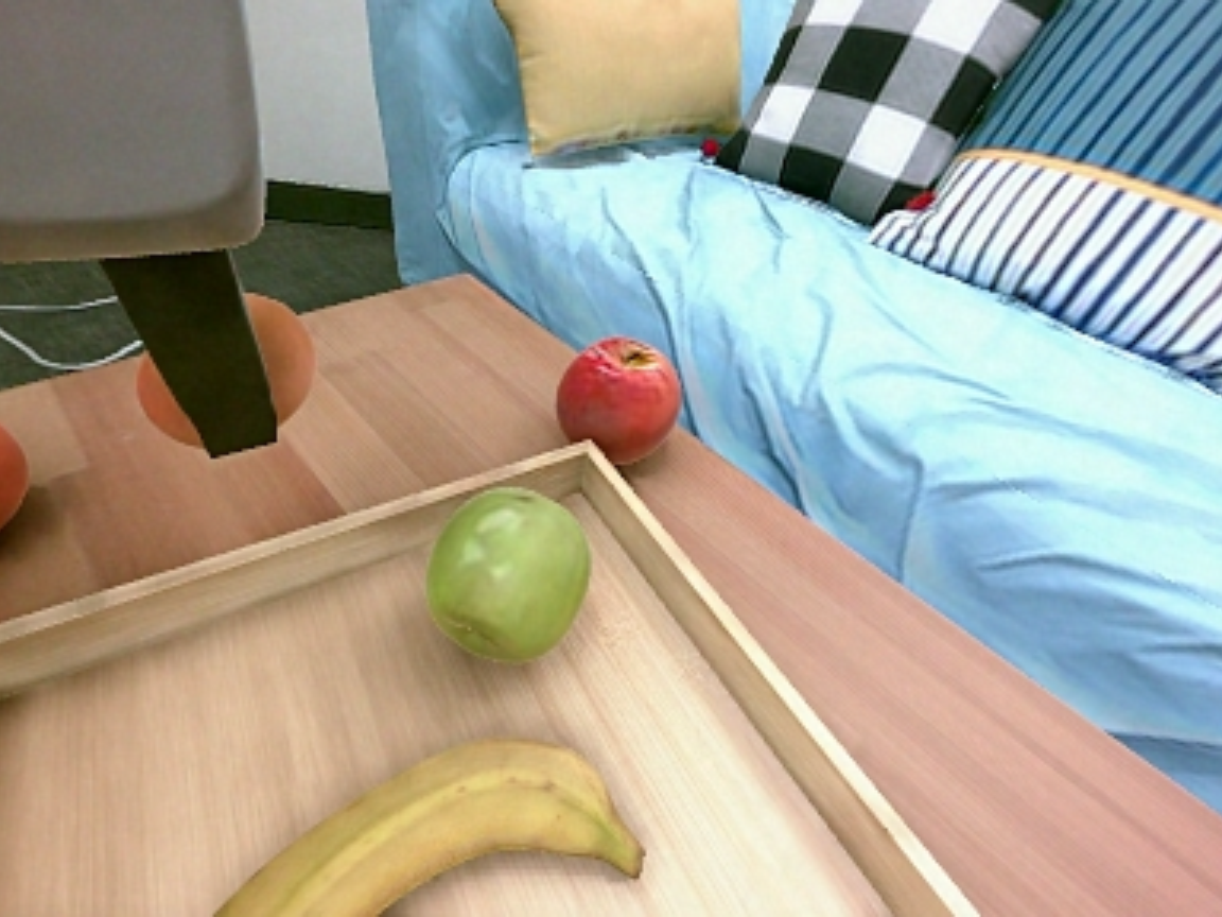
How wide do my fingers need to spread to hold the red apple at (634, 405) in centimeters? Round it.
=> Around 7cm across.
the yellow banana vs the red apple at (634, 405), which is further away
=> The red apple is further.
